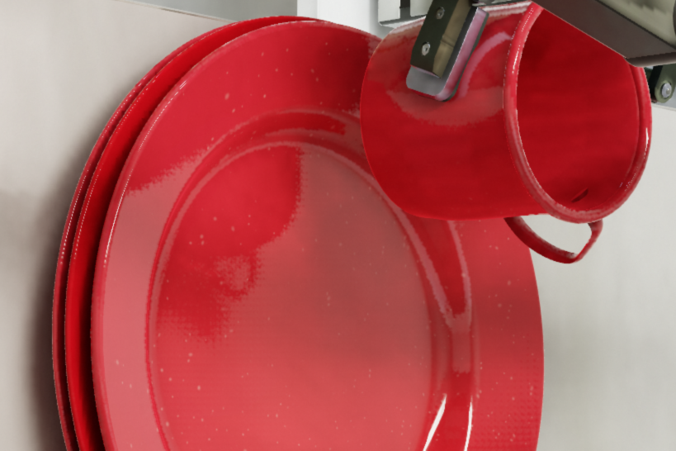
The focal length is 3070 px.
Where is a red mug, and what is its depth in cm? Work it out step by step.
Pixel: (583, 100)
Edges: (364, 72), (646, 164)
Size in the image = sqrt((646 - 364)**2 + (164 - 72)**2) = 297 px
Physical size ~ 11.5 cm
Depth = focal length * physical size / size in the image = 3070 * 11.5 / 297 = 118.9 cm
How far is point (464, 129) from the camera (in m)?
1.161
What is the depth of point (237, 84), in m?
1.199
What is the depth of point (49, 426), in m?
1.157
